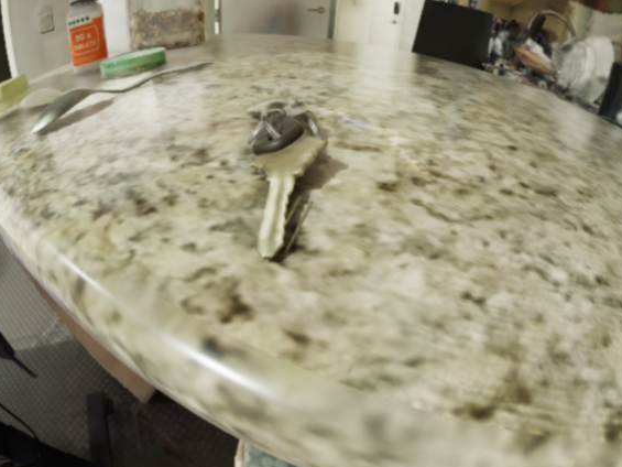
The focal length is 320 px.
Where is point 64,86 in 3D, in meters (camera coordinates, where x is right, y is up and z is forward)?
(-0.274, 0.158, 0.247)

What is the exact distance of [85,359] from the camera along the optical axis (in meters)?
0.94

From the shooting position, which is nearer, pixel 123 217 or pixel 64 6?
pixel 123 217

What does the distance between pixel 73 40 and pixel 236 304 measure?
16.38 inches

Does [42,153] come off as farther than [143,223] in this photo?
Yes

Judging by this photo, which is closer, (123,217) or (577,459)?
(577,459)

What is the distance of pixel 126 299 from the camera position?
0.215 ft

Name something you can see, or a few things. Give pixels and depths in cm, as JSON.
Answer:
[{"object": "metal spoon", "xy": [65, 100], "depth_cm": 14.7}, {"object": "small keys", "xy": [276, 149], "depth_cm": 10.5}, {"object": "yellow sponge", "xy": [14, 85], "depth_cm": 26.9}]

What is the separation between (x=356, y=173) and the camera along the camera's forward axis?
110 millimetres

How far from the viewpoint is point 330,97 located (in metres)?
0.18

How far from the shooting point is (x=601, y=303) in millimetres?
65

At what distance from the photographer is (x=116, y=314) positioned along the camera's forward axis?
64mm

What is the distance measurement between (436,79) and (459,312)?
0.27 meters

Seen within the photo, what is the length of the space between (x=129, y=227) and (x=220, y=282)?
38mm

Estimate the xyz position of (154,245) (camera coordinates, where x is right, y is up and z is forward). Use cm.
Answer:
(-4.2, -0.3, 7.8)

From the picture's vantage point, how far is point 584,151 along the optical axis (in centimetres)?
16.6

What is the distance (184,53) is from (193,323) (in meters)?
0.38

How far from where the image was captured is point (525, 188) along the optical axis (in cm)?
11.2
